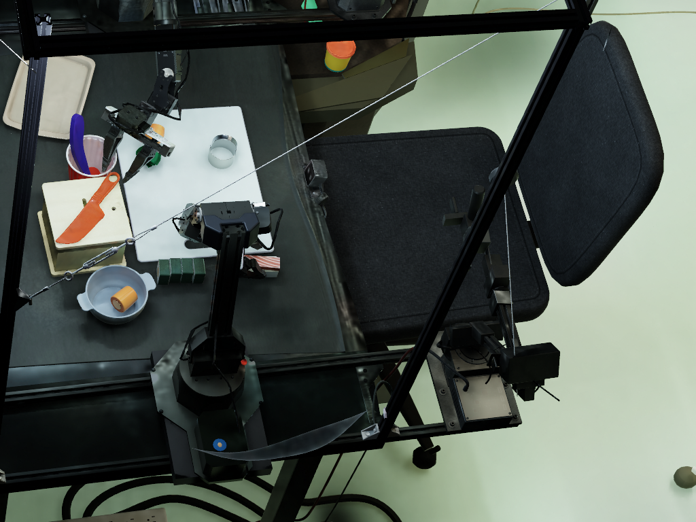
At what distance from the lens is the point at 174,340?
3.704 m

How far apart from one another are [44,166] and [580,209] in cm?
111.5

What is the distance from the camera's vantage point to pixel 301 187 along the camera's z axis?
395.9cm

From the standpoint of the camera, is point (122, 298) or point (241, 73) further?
point (241, 73)

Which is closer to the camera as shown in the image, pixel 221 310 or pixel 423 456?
pixel 221 310

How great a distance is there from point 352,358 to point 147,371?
402mm

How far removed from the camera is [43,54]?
241.0 cm

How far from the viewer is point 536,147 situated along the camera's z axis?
418.9 centimetres

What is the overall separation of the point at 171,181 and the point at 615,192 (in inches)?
35.57

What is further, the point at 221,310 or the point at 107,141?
the point at 107,141

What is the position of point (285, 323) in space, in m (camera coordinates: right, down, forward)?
(-0.124, 0.124, 3.775)

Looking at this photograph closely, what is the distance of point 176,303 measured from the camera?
374.9 cm

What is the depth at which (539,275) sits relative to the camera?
4134 millimetres

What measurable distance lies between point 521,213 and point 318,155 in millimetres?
466

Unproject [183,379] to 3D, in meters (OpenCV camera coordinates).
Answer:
(-0.303, 0.219, 3.528)

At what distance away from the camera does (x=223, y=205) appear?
334.4 cm

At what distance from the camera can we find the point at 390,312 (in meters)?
4.005
